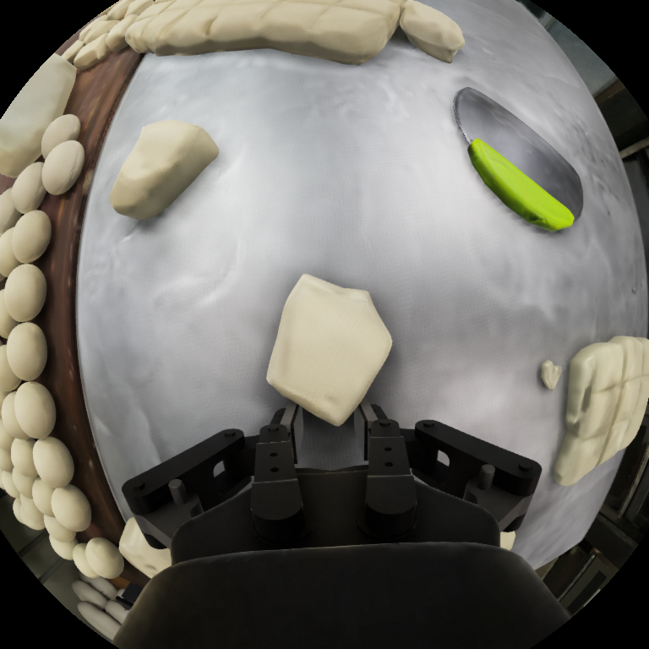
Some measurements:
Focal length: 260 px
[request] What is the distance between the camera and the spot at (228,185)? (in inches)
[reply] 6.1 inches
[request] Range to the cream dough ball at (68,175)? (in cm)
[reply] 13.8 centimetres
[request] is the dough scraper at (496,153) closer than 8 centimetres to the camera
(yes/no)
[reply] No
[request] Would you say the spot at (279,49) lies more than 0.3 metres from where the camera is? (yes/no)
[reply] No
